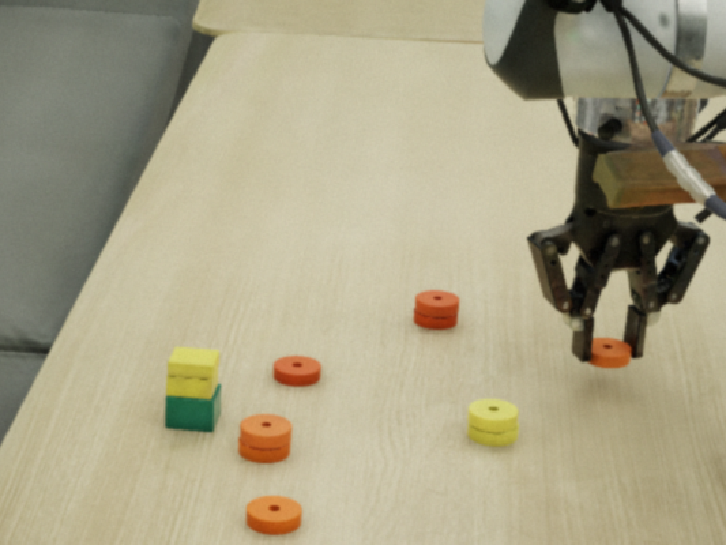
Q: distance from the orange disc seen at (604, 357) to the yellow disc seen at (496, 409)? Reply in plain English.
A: Estimated: 0.12 m.
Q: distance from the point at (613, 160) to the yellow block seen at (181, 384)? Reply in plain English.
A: Estimated: 0.34 m.
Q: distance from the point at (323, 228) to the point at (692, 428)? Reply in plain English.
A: Estimated: 0.48 m.
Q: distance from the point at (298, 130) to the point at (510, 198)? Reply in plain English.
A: Estimated: 0.29 m.
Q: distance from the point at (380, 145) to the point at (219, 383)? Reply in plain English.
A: Estimated: 0.63 m.
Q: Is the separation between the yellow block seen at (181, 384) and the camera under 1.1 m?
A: No.
